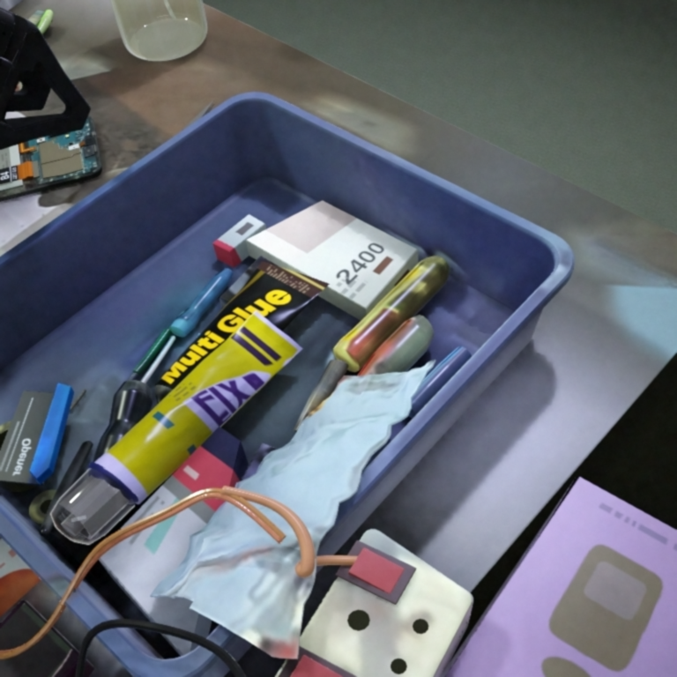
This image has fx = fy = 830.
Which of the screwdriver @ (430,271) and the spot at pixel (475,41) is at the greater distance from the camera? The spot at pixel (475,41).
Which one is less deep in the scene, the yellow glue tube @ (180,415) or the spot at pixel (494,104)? The yellow glue tube @ (180,415).
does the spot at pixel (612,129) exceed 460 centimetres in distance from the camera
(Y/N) N.
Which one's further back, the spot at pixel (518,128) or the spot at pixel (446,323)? The spot at pixel (518,128).
